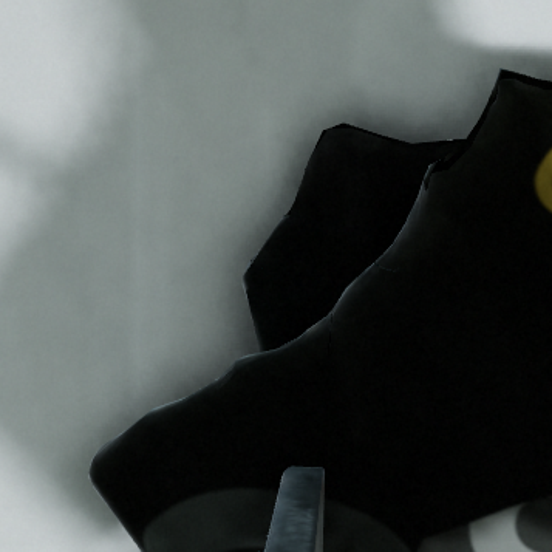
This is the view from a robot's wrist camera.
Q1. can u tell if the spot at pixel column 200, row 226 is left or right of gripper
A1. left

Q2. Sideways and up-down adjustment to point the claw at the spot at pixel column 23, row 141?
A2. left 9.0 centimetres and up 6.3 centimetres

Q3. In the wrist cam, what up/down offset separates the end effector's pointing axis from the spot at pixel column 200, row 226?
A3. up 4.7 centimetres

